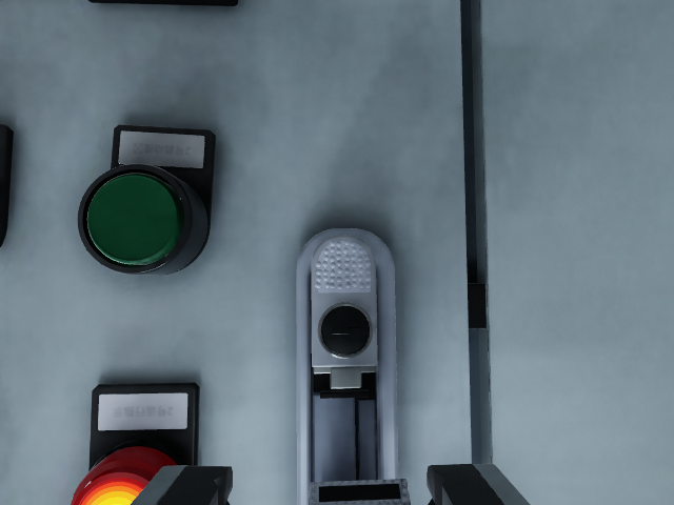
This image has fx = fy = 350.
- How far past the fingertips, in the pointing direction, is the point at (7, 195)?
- The remaining forward travel before the fingers are even with the point at (7, 195) is 2.5 centimetres.
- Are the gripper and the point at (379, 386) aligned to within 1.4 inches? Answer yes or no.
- Yes
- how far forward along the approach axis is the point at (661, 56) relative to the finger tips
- Ignoring sideways offset, the point at (661, 56) is ahead of the fingertips along the approach axis by 3.0 centimetres.
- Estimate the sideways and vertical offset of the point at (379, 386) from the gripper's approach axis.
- In the gripper's frame, pointing the fingers straight at the point at (379, 386) calls for a shift of 1.5 centimetres to the right and 1.7 centimetres up.
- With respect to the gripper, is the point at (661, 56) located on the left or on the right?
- Relative to my fingers, the point at (661, 56) is on my right.
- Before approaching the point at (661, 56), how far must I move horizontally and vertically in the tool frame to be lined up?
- The sideways and vertical offset from the gripper's axis to the point at (661, 56) is 11.7 centimetres to the right and 12.8 centimetres up.
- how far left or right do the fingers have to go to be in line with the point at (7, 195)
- The off-center distance of the point at (7, 195) from the gripper centerline is 10.1 centimetres to the left.
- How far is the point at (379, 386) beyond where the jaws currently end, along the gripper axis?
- The fingertips would draw level with the point at (379, 386) after a forward move of 2.1 centimetres.
